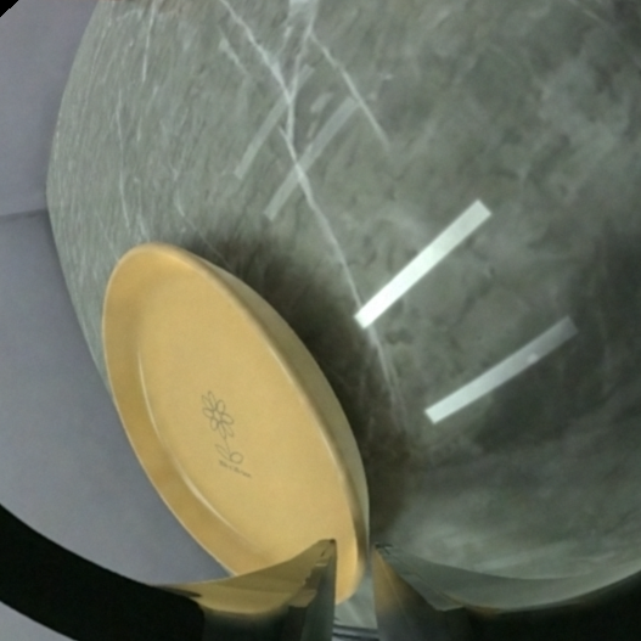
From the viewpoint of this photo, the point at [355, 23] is 7.6 cm away.
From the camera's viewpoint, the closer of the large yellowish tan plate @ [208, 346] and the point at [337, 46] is the point at [337, 46].
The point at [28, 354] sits 31.8 cm from the camera.
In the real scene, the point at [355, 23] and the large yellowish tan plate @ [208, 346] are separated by 14.2 cm, point to point.
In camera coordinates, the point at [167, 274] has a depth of 14.3 cm.
